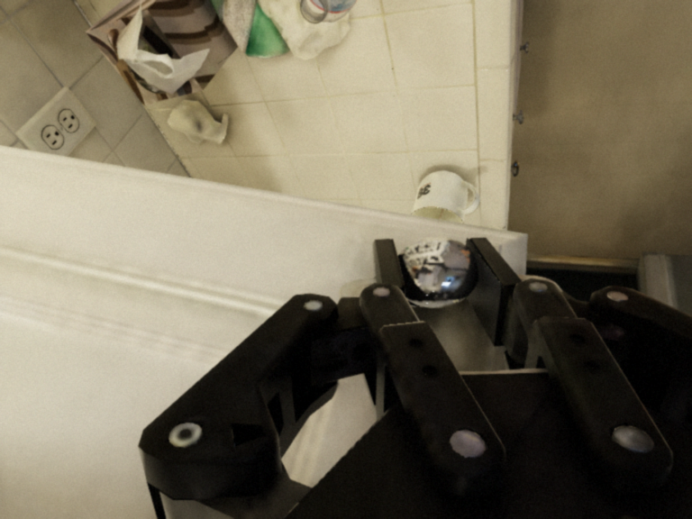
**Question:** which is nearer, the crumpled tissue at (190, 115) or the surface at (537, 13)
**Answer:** The crumpled tissue at (190, 115)

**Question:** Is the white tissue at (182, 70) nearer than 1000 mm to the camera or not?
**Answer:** Yes

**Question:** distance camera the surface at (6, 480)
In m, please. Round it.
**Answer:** About 0.14 m

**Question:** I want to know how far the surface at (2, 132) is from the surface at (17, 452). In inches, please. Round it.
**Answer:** About 25 in

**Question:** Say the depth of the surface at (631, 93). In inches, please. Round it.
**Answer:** About 59 in

